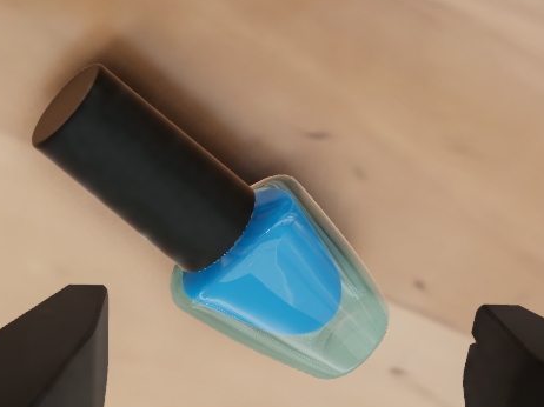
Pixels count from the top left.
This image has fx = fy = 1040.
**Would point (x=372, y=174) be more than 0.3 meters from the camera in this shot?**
No

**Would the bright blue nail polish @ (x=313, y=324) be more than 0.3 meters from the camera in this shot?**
No

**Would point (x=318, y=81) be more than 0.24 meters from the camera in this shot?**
No

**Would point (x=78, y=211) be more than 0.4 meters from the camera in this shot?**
No

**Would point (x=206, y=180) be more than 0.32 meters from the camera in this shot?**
No

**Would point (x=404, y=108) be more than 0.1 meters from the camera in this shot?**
Yes

